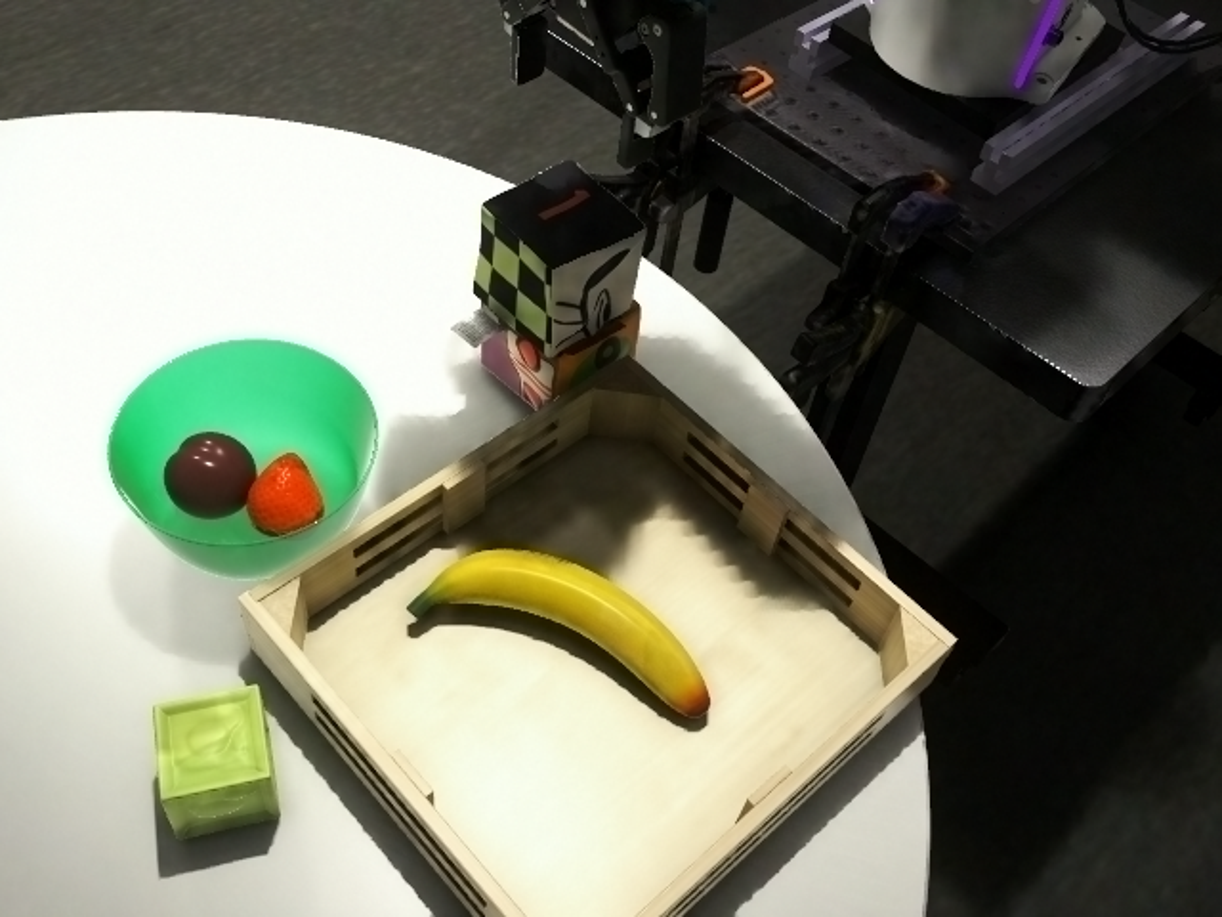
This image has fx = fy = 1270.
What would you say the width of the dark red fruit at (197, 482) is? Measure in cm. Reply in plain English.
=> A grasp on the dark red fruit at (197, 482) requires a jaw opening of about 5 cm.
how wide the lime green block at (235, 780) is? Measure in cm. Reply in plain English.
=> The breadth of the lime green block at (235, 780) is about 6 cm.
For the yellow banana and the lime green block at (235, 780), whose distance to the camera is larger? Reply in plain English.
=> Of the yellow banana and the lime green block at (235, 780), the more remote from the camera is the yellow banana.
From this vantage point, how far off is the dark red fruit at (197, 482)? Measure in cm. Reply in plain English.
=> The dark red fruit at (197, 482) is at a depth of 74 cm.
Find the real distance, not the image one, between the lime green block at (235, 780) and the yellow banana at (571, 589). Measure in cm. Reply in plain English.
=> Taking depth into account, the lime green block at (235, 780) and the yellow banana at (571, 589) are 21 cm apart.
